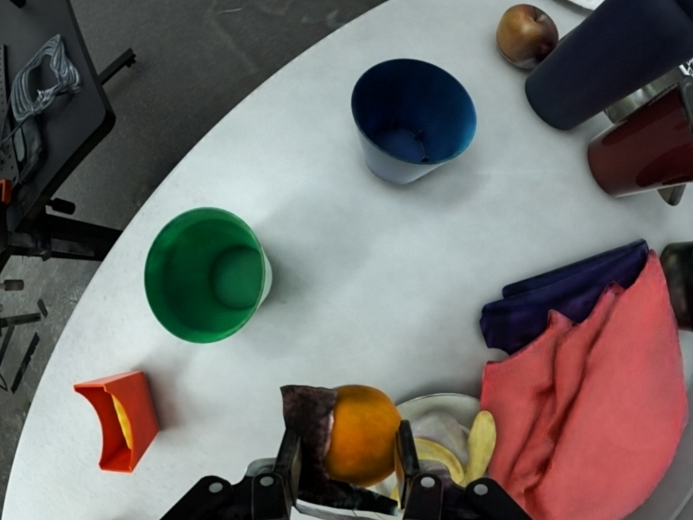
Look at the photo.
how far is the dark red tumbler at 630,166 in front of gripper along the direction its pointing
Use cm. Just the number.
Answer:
10.4
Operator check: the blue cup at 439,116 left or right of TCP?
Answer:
right
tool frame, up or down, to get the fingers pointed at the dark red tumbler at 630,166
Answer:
up
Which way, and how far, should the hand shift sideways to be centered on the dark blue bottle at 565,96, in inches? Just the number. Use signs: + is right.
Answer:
7.4
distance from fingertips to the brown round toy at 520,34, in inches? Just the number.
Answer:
14.0
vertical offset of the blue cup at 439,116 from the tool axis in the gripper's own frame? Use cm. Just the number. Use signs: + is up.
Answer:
17.6
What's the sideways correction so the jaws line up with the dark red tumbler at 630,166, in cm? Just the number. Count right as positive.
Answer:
25.2
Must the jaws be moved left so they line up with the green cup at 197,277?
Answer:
Yes
